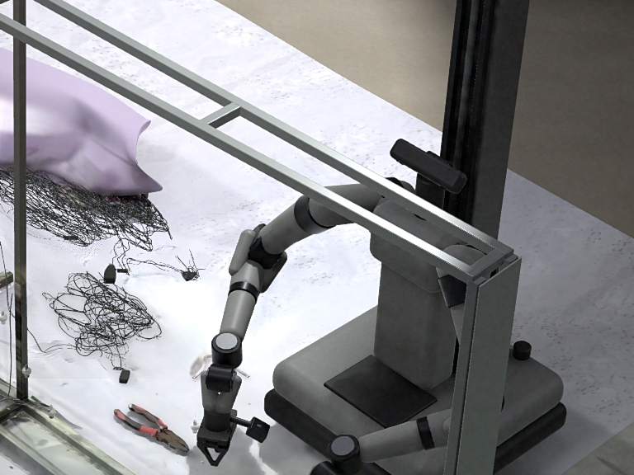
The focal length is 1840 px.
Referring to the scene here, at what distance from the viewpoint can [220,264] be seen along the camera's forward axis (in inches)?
181.35

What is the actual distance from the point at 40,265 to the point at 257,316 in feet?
1.863

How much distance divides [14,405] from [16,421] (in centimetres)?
3.9

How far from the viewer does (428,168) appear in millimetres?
3644

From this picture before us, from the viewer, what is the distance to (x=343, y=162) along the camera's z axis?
3085 mm

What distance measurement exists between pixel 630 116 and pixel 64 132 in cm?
162.0

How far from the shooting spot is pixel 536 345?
14.449ft

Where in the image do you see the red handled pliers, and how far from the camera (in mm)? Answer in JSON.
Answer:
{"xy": [176, 442], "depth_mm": 4044}

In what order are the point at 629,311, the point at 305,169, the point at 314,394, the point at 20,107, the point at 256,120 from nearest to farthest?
the point at 256,120
the point at 20,107
the point at 314,394
the point at 629,311
the point at 305,169

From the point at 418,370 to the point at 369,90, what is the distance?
159.8cm

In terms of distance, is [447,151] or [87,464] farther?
[87,464]

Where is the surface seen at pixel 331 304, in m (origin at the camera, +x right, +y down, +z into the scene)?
(0.035, 0.164, 4.495)

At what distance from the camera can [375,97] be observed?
5.289 metres

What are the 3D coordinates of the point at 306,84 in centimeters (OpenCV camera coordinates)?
(-3.0, -44.3, 532.9)

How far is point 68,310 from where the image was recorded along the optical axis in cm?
441.8

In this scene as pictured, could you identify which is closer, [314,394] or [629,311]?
[314,394]

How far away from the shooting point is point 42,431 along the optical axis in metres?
4.060

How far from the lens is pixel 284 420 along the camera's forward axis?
403.1cm
